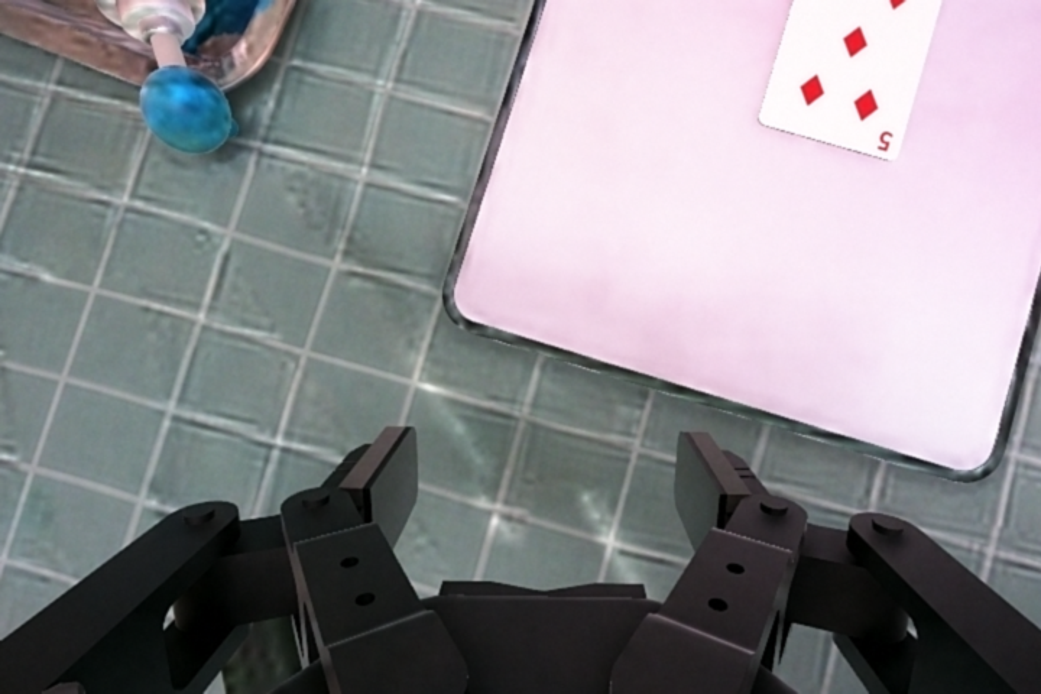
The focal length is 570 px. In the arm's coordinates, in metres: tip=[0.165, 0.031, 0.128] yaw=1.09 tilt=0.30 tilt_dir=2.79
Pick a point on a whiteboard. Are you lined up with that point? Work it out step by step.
Whiteboard: at (597, 151)
Going straight down, the gripper lands at: (555, 435)
Offset right in the picture ~ 0.015 m
Offset up in the picture ~ 0.116 m
Picture right, in the arm's axes = (cos(yaw), sin(yaw)) = (cos(1.09), sin(1.09)) = (0.462, 0.887)
Picture up, in the arm's axes = (-sin(yaw), cos(yaw)) = (-0.887, 0.462)
Move = offset right * picture right + offset up * picture up = 0.015 * (0.462, 0.887) + 0.116 * (-0.887, 0.462) = (-0.096, 0.067) m
Target = tip + move = (0.165, 0.031) + (-0.096, 0.067) = (0.069, 0.098) m
Length of the move = sqrt((-0.096)**2 + 0.067**2) = 0.117 m
Lined up (within 0.02 m)? 0.117 >= 0.02, so no
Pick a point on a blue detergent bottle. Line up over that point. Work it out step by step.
Blue detergent bottle: at (180, 93)
Going straight down, the gripper lands at: (555, 435)
Offset right in the picture ~ -0.133 m
Offset up in the picture ~ 0.120 m
Picture right, in the arm's axes = (cos(yaw), sin(yaw)) = (cos(1.09), sin(1.09)) = (0.462, 0.887)
Picture up, in the arm's axes = (-sin(yaw), cos(yaw)) = (-0.887, 0.462)
Move = offset right * picture right + offset up * picture up = -0.133 * (0.462, 0.887) + 0.120 * (-0.887, 0.462) = (-0.168, -0.063) m
Target = tip + move = (0.165, 0.031) + (-0.168, -0.063) = (-0.003, -0.032) m
Length of the move = sqrt((-0.168)**2 + (-0.063)**2) = 0.179 m
Lined up to begin with (within 0.02 m)? 0.179 >= 0.02, so no
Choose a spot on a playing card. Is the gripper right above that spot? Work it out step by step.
Playing card: at (834, 51)
Going straight down, the gripper lands at: (555, 435)
Offset right in the picture ~ 0.110 m
Offset up in the picture ~ 0.157 m
Picture right, in the arm's axes = (cos(yaw), sin(yaw)) = (cos(1.09), sin(1.09)) = (0.462, 0.887)
Picture up, in the arm's axes = (-sin(yaw), cos(yaw)) = (-0.887, 0.462)
Move = offset right * picture right + offset up * picture up = 0.110 * (0.462, 0.887) + 0.157 * (-0.887, 0.462) = (-0.088, 0.170) m
Target = tip + move = (0.165, 0.031) + (-0.088, 0.170) = (0.077, 0.201) m
Length of the move = sqrt((-0.088)**2 + 0.170**2) = 0.191 m
Lined up (within 0.02 m)? 0.191 >= 0.02, so no
